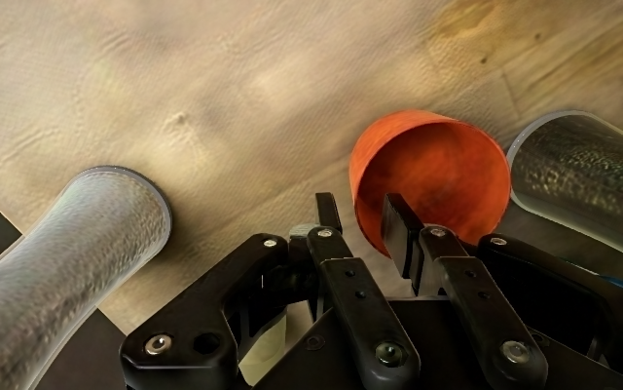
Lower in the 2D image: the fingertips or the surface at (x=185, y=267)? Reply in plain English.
The surface at (x=185, y=267) is lower in the 2D image.

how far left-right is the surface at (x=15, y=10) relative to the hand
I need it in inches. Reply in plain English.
Looks like 6.3 in to the left.

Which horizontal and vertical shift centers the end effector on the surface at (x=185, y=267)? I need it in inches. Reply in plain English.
Slide 3.8 in to the left and 2.4 in down.

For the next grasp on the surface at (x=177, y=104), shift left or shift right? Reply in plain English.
Easy: left.

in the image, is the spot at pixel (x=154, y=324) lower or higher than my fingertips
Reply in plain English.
In the image, the spot at pixel (x=154, y=324) appears lower than the fingertips.

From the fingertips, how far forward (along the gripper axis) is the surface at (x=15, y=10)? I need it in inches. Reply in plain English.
2.3 in in the pointing direction.

